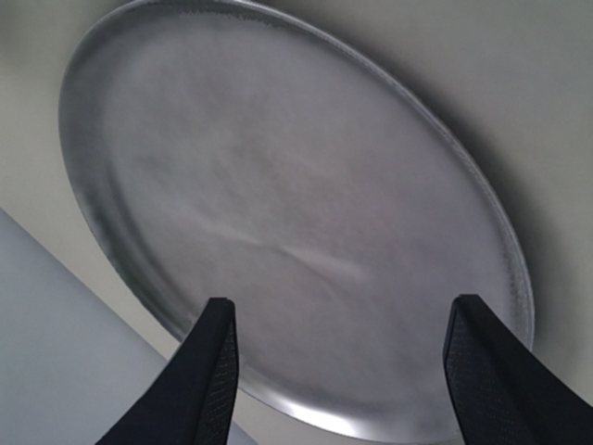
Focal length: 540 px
Question: How far across, left or right, is the surface at (521, 171) from the jaws in cm? Leave out the unit. Count right as positive.
Answer: +6.5

Question: The surface at (135, 65) — depth in cm? Leave out the unit.
Answer: 25.1

Question: How far ahead, along the approach direction, is the surface at (521, 171) from the gripper fingers in cm? Leave out the unit.
Answer: 6.6

Question: Sideways distance, fingertips to the surface at (135, 65) in cm? Leave out the unit. Positive means right.
Answer: -8.5

